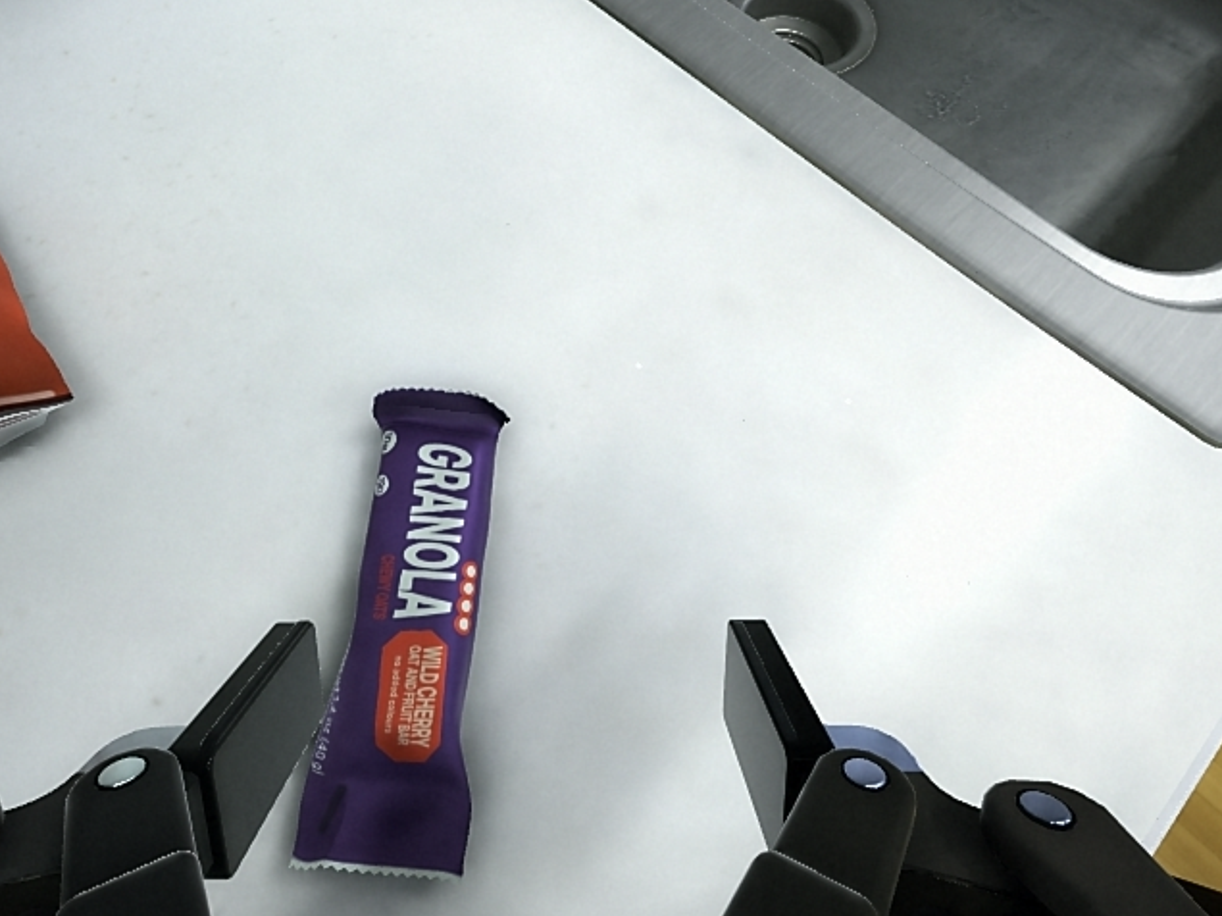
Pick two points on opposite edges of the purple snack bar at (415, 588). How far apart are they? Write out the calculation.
Physical size ≈ 14.1 cm
Opposite edges: (375, 873), (444, 390)
Apparent size = √((444 − 375)² + (873 − 390)²) = 488 px
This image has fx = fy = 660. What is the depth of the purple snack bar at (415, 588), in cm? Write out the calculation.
Distance from the camera = focal length × physical size / apparent size = 660 × 14.1 / 488 = 19.1 cm
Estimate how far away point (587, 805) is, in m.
0.20
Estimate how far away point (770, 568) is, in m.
0.22
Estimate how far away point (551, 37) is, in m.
0.31
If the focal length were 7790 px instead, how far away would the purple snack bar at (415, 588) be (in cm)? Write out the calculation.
Distance from the camera = focal length × physical size / apparent size = 7790 × 14.1 / 488 = 225.1 cm
